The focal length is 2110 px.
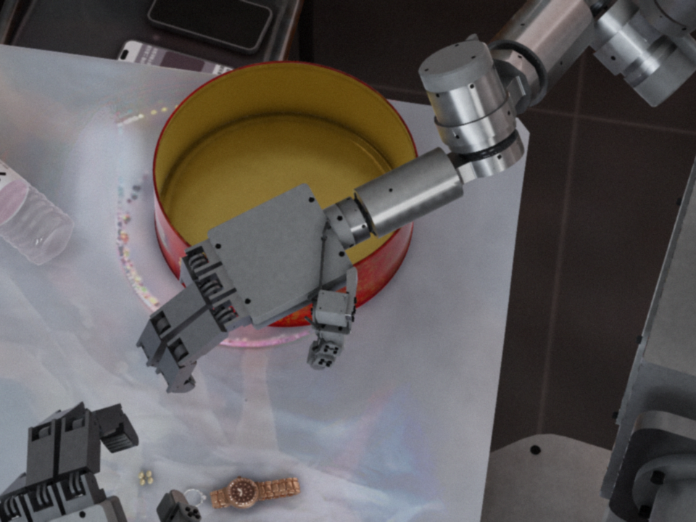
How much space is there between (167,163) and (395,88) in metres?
1.09

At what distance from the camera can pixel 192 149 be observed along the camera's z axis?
225.5 centimetres

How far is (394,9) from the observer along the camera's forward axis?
3.34 meters

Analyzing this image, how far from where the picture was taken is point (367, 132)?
2.26 m

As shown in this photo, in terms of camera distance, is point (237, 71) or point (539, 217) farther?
point (539, 217)

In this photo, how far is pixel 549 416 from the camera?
296.5cm

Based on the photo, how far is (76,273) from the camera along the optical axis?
2169 mm

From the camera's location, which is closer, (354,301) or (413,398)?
(354,301)

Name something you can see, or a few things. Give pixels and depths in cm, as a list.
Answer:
- rose gold wristwatch [237,495]: 203.0 cm

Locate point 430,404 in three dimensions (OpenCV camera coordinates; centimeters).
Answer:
(8.2, 14.3, 210.4)

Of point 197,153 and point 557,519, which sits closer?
point 197,153

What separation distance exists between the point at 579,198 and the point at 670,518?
168.4 centimetres

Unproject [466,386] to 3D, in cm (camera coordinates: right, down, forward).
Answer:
(11.9, 12.6, 211.6)

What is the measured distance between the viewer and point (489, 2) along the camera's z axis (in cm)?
335.8

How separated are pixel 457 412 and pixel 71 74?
0.58m

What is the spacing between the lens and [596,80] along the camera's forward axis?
3.28m

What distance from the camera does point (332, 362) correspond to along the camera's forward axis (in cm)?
194.3

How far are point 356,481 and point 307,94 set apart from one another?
44.6cm
